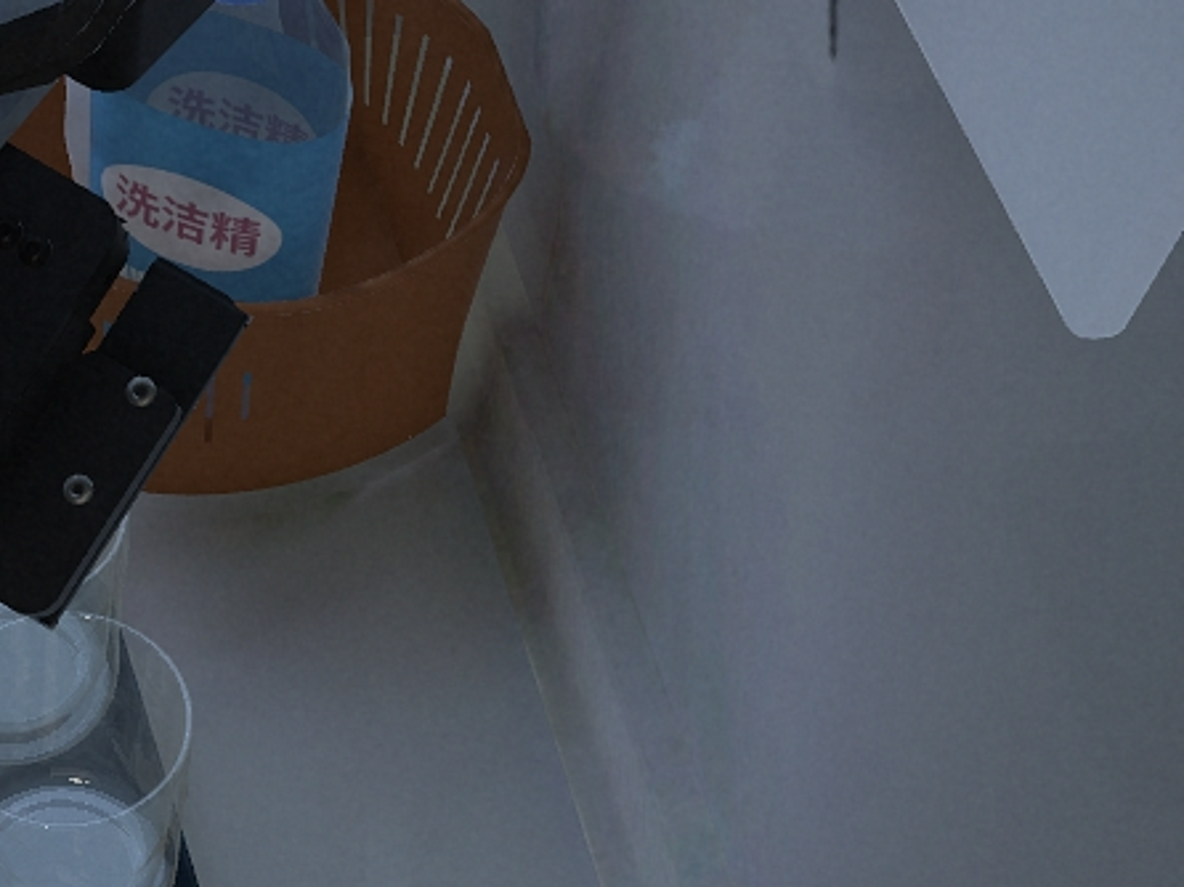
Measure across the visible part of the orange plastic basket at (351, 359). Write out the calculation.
Physical size ≈ 17.6 cm
Edge pixels: (280, 485), (475, 16)
Size in pixels = √((475 − 280)² + (485 − 16)²) = 508 px
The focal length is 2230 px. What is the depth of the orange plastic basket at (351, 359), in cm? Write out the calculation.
Distance from the camera = focal length × physical size ÷ size in pixels = 2230 × 17.6 ÷ 508 = 77.3 cm
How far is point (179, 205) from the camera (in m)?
0.685
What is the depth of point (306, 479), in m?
0.760
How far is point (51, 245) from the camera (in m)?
0.376
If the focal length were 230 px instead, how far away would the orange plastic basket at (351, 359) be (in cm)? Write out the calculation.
Distance from the camera = focal length × physical size ÷ size in pixels = 230 × 17.6 ÷ 508 = 8.0 cm
